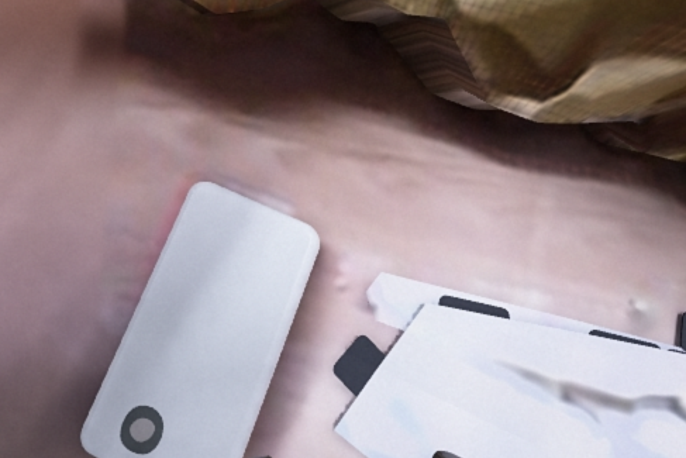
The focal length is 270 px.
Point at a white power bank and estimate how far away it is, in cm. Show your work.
Pixel: (203, 398)
Edges: (128, 327), (266, 390)
Span in pixels = √((266 - 128)² + (390 - 327)²) = 152 px
Actual span ≈ 8.0 cm
Depth = focal length · actual span / span in pixels = 270 · 8.0 / 152 = 14.2 cm
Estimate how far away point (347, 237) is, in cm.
16.5
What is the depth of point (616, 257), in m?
0.160
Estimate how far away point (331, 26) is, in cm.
18.8
